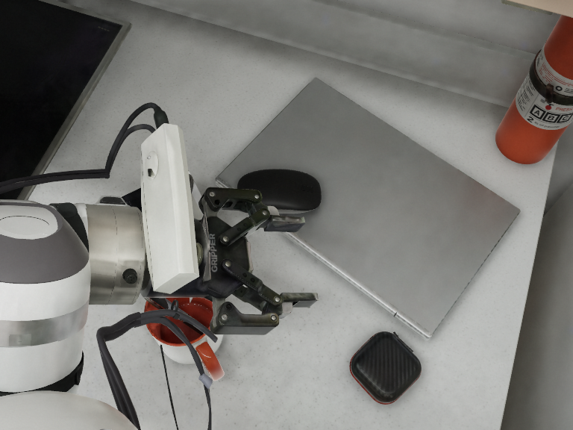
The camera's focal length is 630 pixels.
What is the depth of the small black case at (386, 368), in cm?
72.8
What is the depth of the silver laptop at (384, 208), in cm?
87.4
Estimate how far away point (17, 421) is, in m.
0.225
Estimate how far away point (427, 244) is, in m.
0.836
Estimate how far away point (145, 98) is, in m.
0.958
